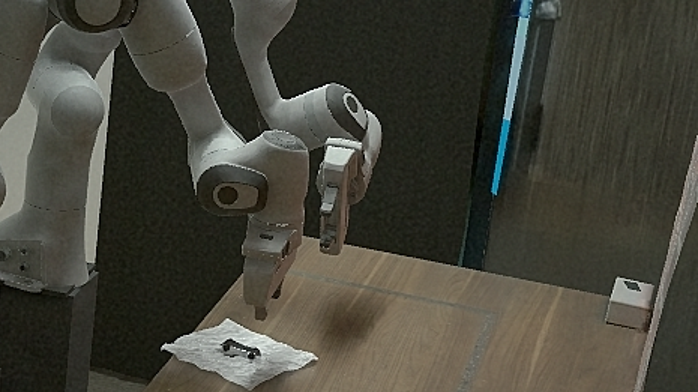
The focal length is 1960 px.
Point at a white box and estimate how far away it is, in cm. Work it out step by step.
Location: (631, 310)
Opposite edges: (609, 299), (649, 308)
Size in pixels = √((649 − 609)² + (308 − 299)²) = 41 px
Real size ≈ 7.4 cm
Distance = focal length × real size ÷ size in pixels = 1960 × 7.4 ÷ 41 = 353.8 cm
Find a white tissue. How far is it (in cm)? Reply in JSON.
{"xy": [249, 371], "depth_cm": 319.3}
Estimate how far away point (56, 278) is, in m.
3.44
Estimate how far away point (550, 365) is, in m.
3.37
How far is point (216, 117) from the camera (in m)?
3.10
